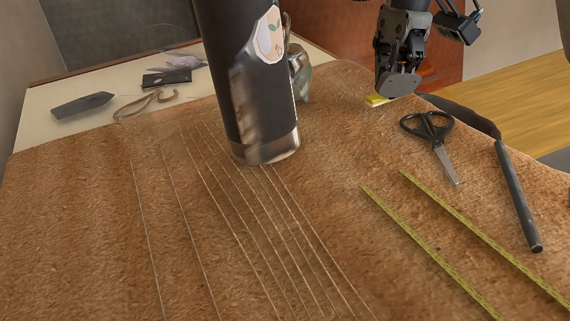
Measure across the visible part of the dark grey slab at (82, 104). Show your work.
Real size ~ 11.4 cm
Edges: (52, 115), (114, 94)
Size in the image = sqrt((114 - 52)**2 + (115 - 94)**2) = 65 px
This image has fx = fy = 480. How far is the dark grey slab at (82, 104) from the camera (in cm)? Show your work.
Distance from the camera = focal length * real size / size in the image = 480 * 11.4 / 65 = 84.2 cm
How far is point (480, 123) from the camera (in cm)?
138.0
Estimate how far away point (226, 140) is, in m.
0.684
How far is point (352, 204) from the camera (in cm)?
51.1
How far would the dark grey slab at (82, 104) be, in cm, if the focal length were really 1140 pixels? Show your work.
Distance from the camera = focal length * real size / size in the image = 1140 * 11.4 / 65 = 199.9 cm
